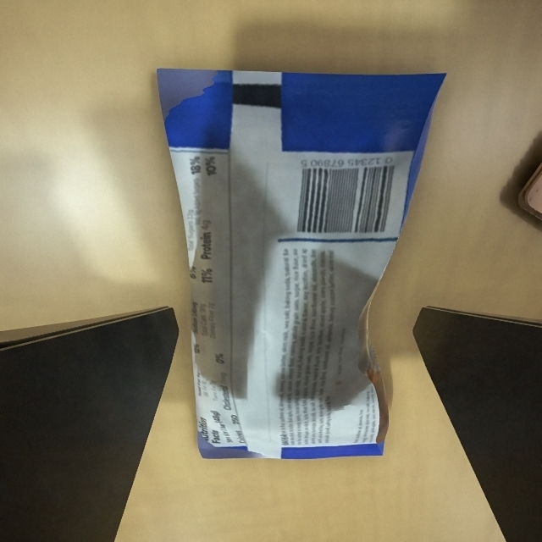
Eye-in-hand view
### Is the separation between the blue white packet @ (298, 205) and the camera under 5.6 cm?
Nope

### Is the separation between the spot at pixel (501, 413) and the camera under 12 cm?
Yep

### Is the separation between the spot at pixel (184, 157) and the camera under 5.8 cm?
Nope

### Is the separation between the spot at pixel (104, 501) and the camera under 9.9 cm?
Yep

